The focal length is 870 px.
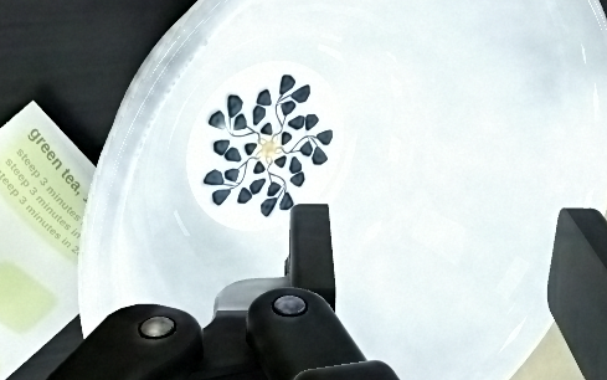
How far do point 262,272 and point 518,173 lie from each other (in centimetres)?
7.9

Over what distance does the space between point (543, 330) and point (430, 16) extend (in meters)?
0.092

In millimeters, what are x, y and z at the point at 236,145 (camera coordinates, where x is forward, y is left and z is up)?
(240, 19, 12)

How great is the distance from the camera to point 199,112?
0.755 ft

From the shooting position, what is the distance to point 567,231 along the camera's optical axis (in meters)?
0.161

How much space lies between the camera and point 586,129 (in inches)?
8.97

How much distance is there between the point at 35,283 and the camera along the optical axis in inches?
8.77

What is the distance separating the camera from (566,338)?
160 millimetres

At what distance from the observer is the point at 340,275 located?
26.4 cm

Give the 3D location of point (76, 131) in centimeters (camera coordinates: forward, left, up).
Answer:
(22.2, 5.8, 1.5)

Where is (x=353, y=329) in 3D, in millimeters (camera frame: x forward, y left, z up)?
(255, -15, -41)

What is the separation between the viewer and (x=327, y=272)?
5.40 inches

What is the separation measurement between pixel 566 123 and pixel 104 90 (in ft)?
0.394

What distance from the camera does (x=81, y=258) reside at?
0.161 meters

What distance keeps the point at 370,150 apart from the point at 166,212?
0.218ft

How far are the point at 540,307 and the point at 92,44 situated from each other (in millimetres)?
140

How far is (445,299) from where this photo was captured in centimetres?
25.4
